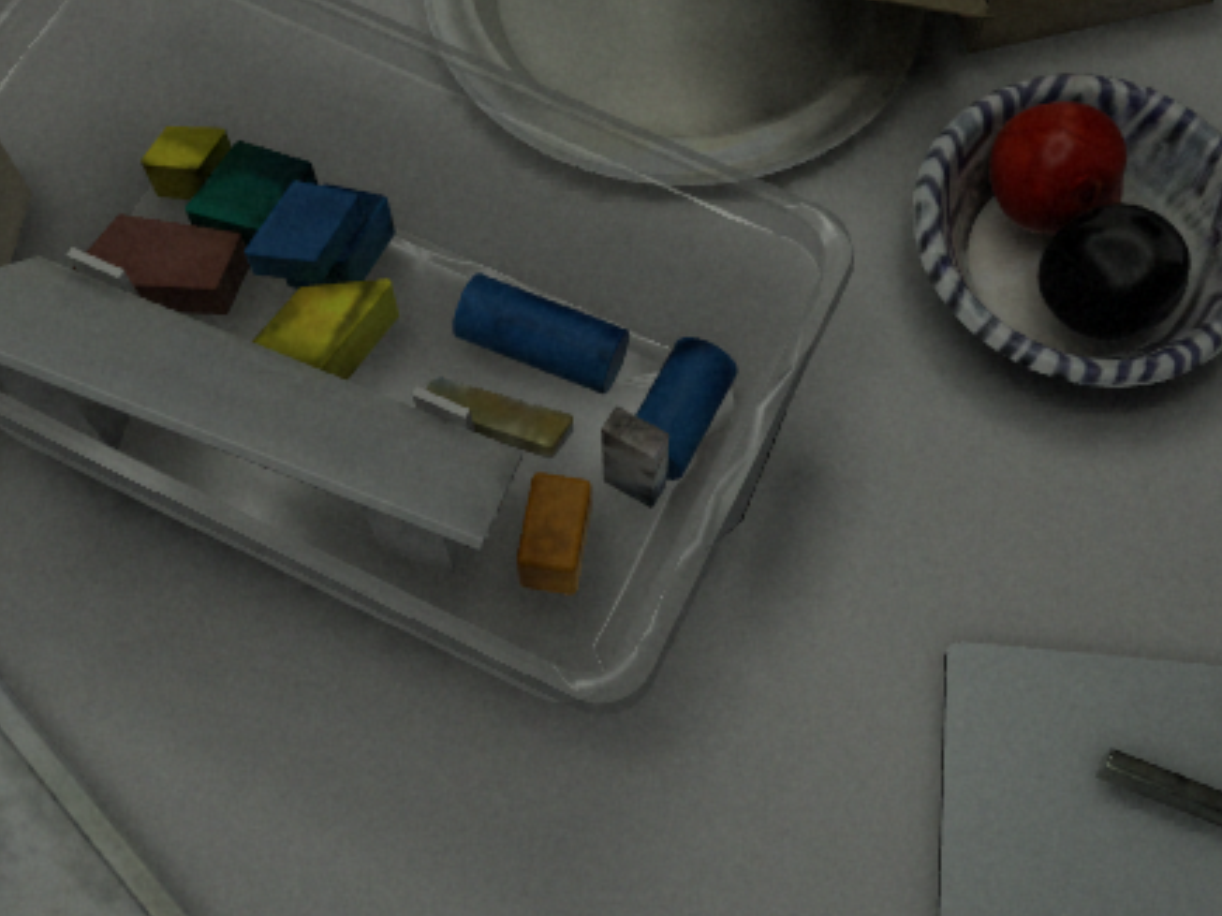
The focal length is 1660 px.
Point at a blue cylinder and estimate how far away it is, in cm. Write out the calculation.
Pixel: (700, 383)
Endpoints: (649, 389), (710, 422)
Size in pixels = √((710 - 649)² + (422 - 389)²) = 69 px
Physical size ≈ 2.8 cm
Distance = focal length × physical size / size in pixels = 1660 × 2.8 / 69 = 67.4 cm
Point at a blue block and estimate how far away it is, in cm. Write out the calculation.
Pixel: (290, 240)
Endpoints: (275, 277), (333, 188)
Size in pixels = √((333 - 275)² + (277 - 188)²) = 106 px
Physical size ≈ 4.4 cm
Distance = focal length × physical size / size in pixels = 1660 × 4.4 / 106 = 68.9 cm
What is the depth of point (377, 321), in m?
0.698
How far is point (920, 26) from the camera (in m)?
0.766
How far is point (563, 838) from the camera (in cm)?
63.6
